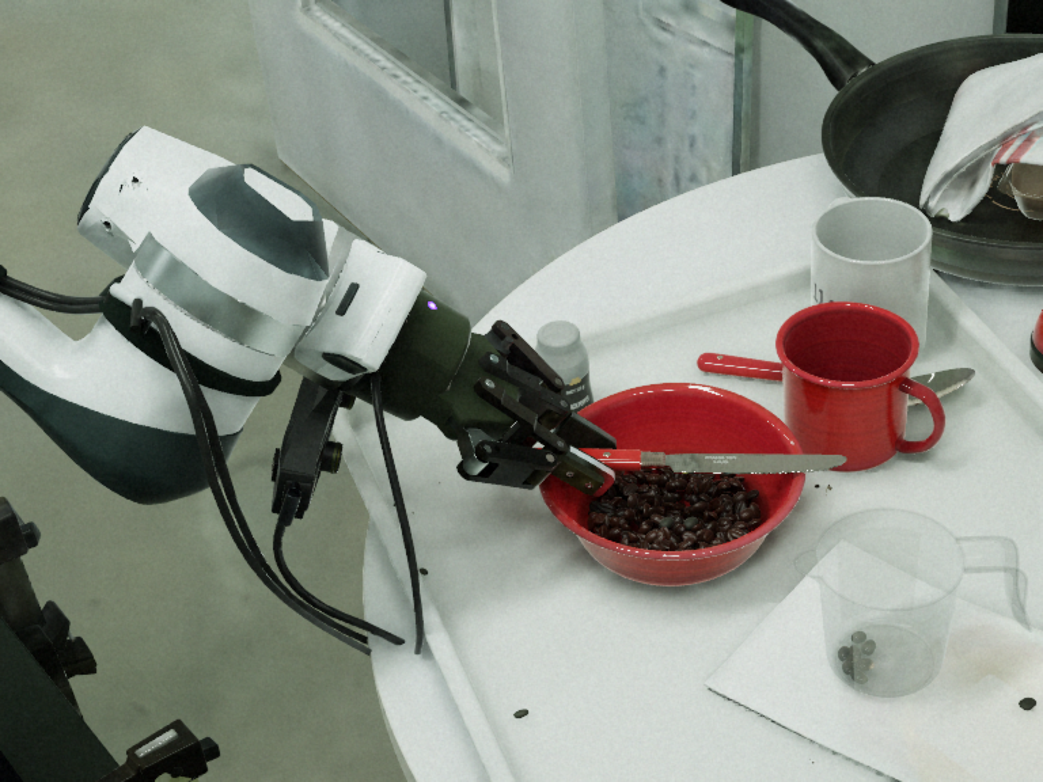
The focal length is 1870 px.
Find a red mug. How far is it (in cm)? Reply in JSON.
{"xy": [823, 384], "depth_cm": 117.5}
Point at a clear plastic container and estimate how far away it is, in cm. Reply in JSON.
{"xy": [894, 584], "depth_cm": 109.7}
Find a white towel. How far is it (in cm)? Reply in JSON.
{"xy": [964, 167], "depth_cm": 141.4}
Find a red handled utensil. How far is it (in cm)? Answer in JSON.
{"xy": [739, 363], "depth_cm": 130.8}
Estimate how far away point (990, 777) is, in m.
1.019
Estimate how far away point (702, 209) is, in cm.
149.2
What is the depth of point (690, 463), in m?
1.159
